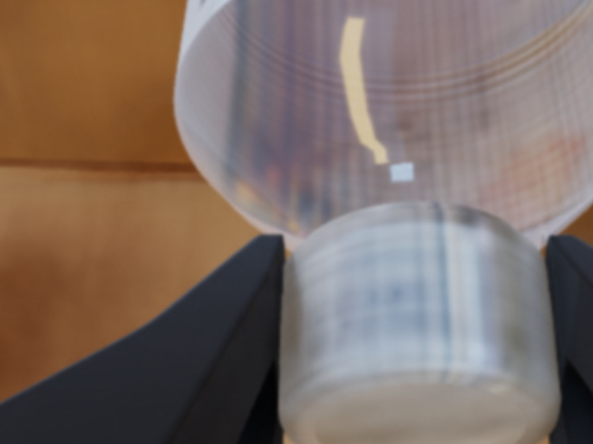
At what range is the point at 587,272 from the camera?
94 mm

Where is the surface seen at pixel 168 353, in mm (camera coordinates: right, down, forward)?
(-9, 9, 75)

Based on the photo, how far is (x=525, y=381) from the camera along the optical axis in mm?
98

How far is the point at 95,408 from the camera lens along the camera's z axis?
65mm

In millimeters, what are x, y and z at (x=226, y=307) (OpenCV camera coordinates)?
(-6, 7, 85)

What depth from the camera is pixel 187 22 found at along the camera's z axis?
12.6 cm

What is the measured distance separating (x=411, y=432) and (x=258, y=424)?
16 millimetres

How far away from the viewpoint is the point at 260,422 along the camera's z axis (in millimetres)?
104

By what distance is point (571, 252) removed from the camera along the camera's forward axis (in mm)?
102

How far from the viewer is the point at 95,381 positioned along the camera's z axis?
69mm

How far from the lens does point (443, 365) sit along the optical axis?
3.75 inches

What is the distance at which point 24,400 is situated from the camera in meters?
0.066

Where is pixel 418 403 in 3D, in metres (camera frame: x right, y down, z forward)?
(0.012, 0.017, 0.101)
